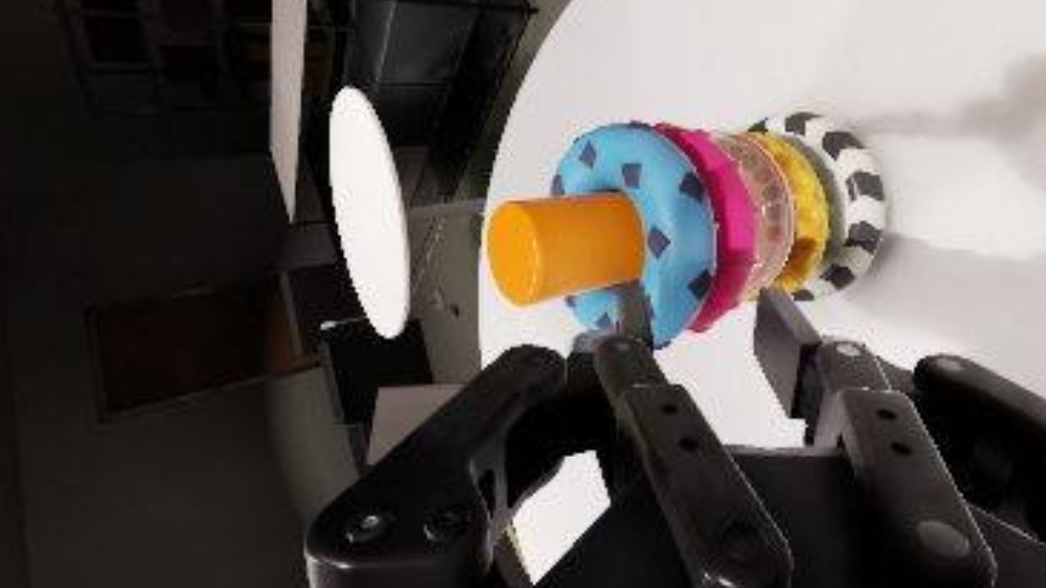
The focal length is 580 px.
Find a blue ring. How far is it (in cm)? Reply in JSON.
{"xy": [669, 196], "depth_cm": 20.8}
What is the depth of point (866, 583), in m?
0.073
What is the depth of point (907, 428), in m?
0.092
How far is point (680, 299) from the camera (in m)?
0.214
